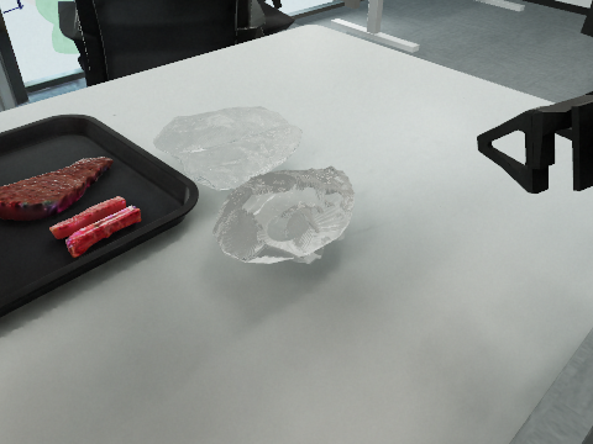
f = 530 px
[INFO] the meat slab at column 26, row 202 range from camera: 58.4 centimeters
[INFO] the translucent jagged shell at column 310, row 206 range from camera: 52.5 centimeters
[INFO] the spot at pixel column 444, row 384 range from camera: 43.2 centimeters
